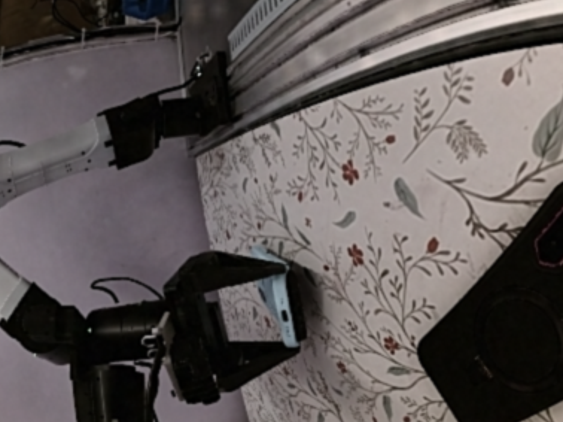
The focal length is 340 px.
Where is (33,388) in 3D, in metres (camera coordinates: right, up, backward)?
(-0.583, -0.374, -0.560)

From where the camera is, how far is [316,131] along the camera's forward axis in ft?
0.906

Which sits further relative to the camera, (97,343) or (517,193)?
(97,343)

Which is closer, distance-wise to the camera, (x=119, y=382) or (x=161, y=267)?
(x=119, y=382)

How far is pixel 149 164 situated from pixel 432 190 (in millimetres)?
633

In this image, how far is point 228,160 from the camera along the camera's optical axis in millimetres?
485

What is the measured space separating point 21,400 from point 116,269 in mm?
413

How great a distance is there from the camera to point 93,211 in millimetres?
638

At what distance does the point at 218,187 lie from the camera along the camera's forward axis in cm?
55.5

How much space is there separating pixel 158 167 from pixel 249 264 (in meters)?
0.484

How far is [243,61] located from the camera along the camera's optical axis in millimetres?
386

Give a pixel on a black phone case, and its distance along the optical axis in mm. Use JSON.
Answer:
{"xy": [532, 313], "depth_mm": 117}

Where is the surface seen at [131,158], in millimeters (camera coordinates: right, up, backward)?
(-213, 80, -455)

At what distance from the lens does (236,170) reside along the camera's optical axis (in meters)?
0.464

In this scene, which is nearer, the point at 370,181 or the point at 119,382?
the point at 370,181

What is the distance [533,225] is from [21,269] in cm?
79.7

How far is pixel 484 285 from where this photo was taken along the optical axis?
141 mm

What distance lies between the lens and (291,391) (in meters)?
0.433

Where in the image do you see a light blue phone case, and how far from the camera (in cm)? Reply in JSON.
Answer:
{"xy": [277, 282], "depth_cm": 28.3}
